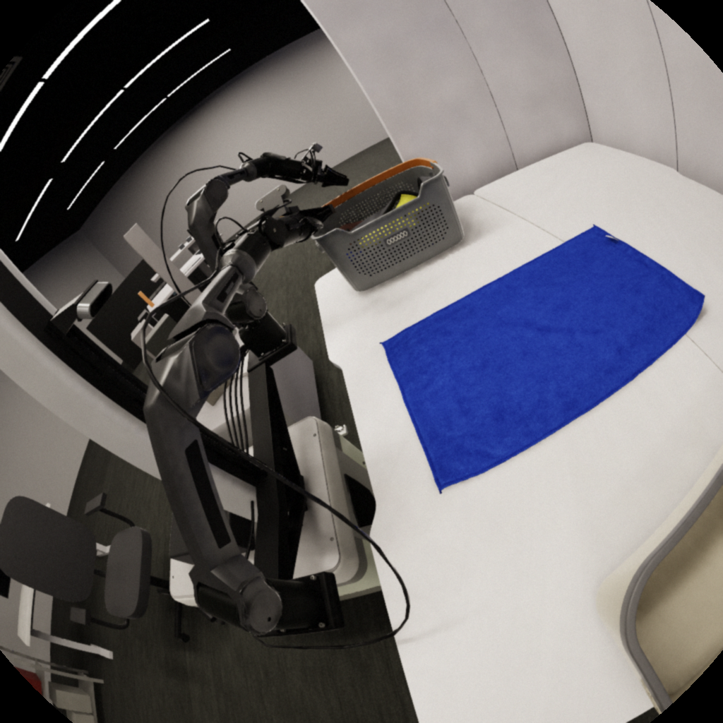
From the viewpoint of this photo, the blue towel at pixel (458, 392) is 19.5 inches away.
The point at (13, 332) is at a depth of 9.9 inches.
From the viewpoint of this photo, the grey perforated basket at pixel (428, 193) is 25.2 inches away.
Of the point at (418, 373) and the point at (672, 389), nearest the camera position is the point at (672, 389).
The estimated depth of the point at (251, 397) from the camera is 29.8 inches.
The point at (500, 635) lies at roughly 9.8 inches from the camera.
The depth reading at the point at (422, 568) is 13.9 inches.
